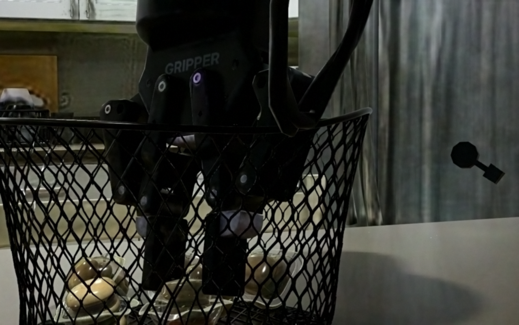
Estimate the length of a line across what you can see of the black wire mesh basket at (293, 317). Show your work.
True span ≈ 15.6 cm
Edges: (5, 216), (346, 216)
Span in the image = 346 - 5 = 341 px
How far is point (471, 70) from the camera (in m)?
1.098
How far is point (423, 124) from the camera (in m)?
1.207
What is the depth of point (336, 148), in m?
0.361
